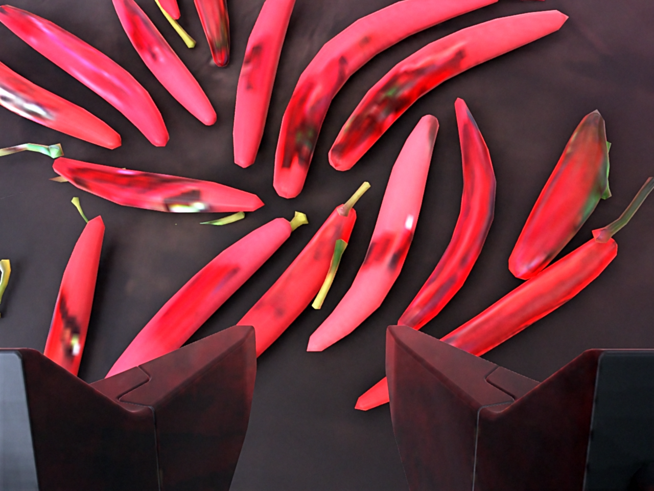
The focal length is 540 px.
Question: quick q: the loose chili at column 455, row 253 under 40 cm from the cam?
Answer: yes

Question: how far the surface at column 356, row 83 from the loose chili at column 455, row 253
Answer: Close to 9.9 cm.

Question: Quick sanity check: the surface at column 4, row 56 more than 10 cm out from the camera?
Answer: yes

